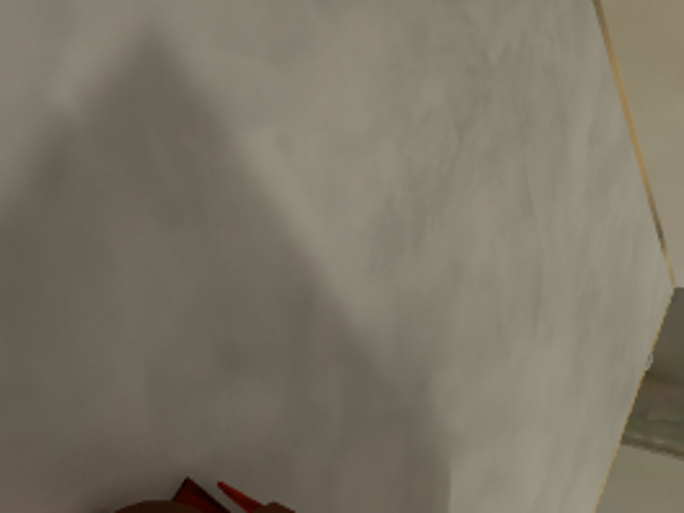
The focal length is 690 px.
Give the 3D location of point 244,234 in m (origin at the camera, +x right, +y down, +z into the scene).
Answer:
(-0.028, -0.005, 0.190)

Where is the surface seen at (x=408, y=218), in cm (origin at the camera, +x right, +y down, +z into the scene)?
(2.2, -1.1, 25.3)

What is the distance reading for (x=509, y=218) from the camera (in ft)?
1.037

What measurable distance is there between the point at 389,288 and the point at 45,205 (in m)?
0.135

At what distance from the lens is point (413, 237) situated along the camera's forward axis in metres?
0.257

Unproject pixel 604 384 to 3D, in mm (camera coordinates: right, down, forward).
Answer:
(163, 85, 453)

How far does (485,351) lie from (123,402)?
0.634 ft

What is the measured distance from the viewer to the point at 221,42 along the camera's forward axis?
0.178 metres

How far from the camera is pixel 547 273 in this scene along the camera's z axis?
35.8cm

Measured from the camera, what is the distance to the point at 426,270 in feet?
0.876

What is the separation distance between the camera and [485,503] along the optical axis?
0.337 m

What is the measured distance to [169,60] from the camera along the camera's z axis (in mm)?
165

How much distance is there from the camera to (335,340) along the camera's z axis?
0.746 feet

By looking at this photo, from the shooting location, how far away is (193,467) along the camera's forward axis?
0.597 ft
